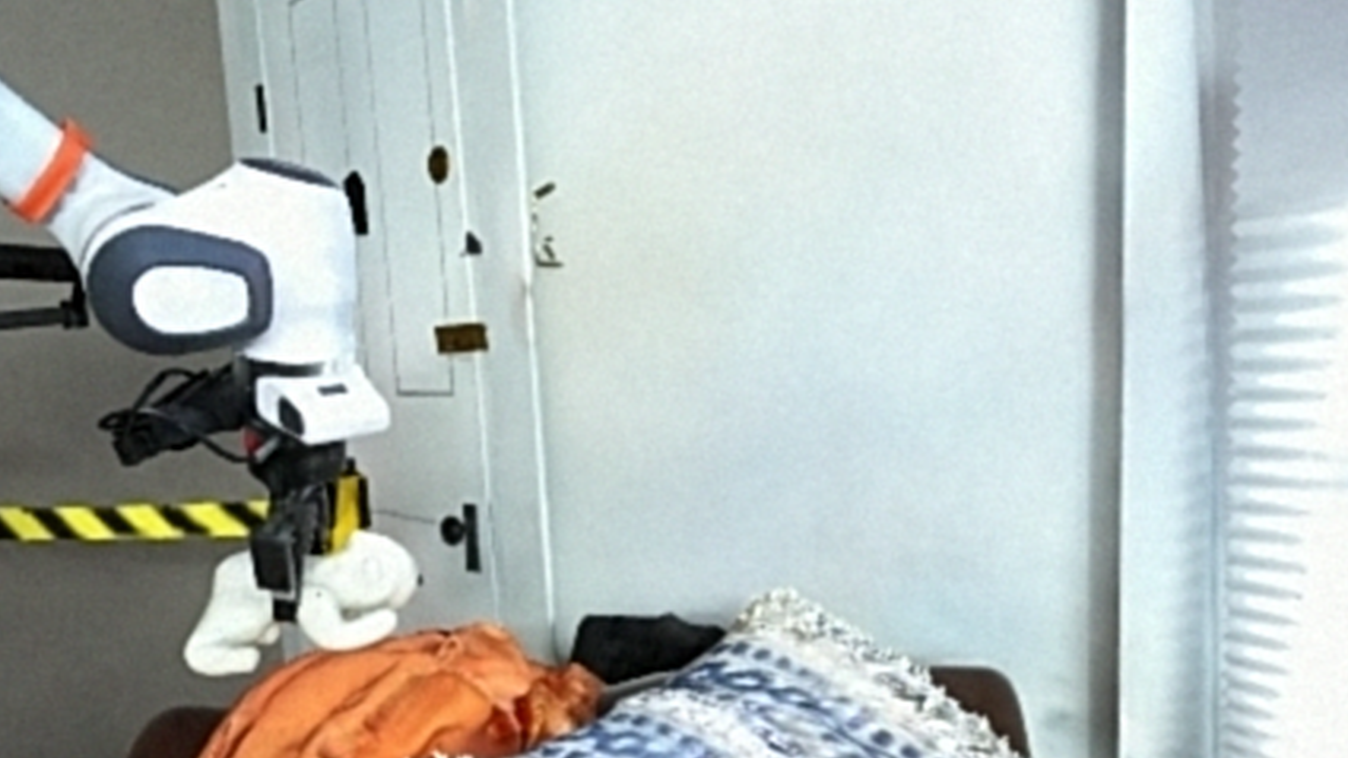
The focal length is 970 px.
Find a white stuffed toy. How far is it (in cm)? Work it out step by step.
Location: (328, 613)
Endpoints: (350, 650), (368, 533)
Size in the image = sqrt((368 - 350)^2 + (650 - 533)^2) = 118 px
Actual size: about 9.7 cm
Distance from the camera = focal length * actual size / size in the image = 970 * 9.7 / 118 = 79.7 cm
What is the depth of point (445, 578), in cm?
189.6
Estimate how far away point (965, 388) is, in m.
1.05
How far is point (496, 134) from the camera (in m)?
1.58
